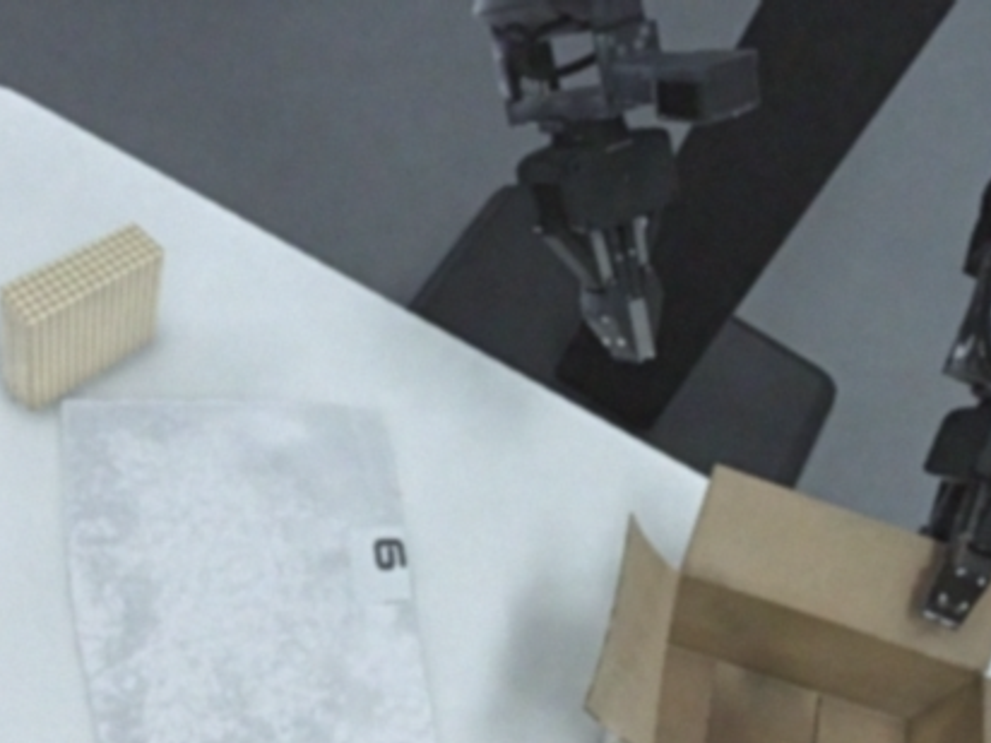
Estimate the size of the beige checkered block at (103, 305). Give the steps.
Physical size ≈ 11.0 cm
Endpoints: (2, 356), (160, 277)
Size in pixels = sqrt((160 - 2)^2 + (356 - 277)^2) = 177 px
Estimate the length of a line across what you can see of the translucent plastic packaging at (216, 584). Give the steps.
Physical size ≈ 21.6 cm
Endpoints: (72, 604), (408, 558)
Size in pixels = sqrt((408 - 72)^2 + (604 - 558)^2) = 339 px
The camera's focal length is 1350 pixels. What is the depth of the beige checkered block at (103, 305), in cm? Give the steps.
Distance from the camera = focal length * physical size / size in pixels = 1350 * 11.0 / 177 = 83.9 cm
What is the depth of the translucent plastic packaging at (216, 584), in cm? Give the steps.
Distance from the camera = focal length * physical size / size in pixels = 1350 * 21.6 / 339 = 86.0 cm
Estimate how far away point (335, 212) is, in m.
2.08
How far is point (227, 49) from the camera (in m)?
2.18
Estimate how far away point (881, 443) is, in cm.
218.8
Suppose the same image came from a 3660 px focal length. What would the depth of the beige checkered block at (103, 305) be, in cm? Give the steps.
Distance from the camera = focal length * physical size / size in pixels = 3660 * 11.0 / 177 = 227.5 cm
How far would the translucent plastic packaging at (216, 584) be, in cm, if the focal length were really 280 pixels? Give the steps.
Distance from the camera = focal length * physical size / size in pixels = 280 * 21.6 / 339 = 17.8 cm
